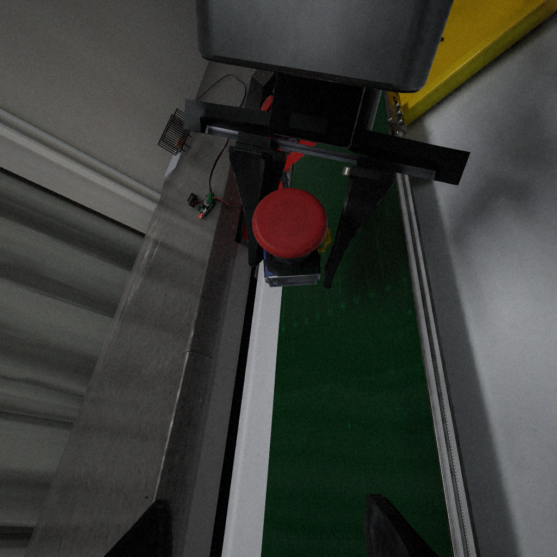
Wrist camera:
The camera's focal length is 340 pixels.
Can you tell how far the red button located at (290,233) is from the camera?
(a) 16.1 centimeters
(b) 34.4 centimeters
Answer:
a
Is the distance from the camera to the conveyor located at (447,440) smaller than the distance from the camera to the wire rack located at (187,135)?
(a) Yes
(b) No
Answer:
a
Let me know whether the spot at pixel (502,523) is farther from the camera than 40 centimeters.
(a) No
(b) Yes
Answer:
a
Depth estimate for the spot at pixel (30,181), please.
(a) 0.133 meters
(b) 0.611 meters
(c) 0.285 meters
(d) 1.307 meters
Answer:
d
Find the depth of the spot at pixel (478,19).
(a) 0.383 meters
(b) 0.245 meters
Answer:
a
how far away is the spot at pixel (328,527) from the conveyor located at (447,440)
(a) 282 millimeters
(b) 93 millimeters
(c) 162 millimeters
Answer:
b
